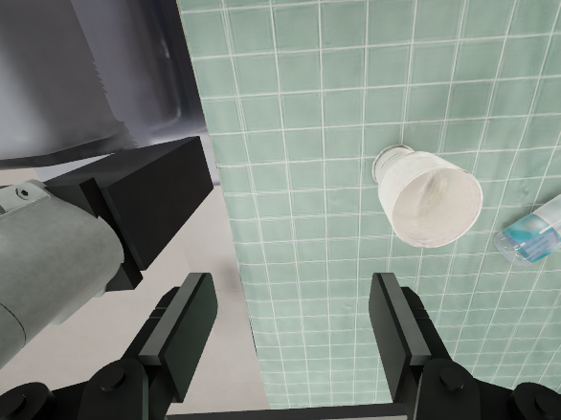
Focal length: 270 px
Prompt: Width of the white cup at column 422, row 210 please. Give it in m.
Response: 0.079 m.

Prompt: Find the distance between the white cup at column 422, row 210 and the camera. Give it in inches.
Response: 12.1 in.

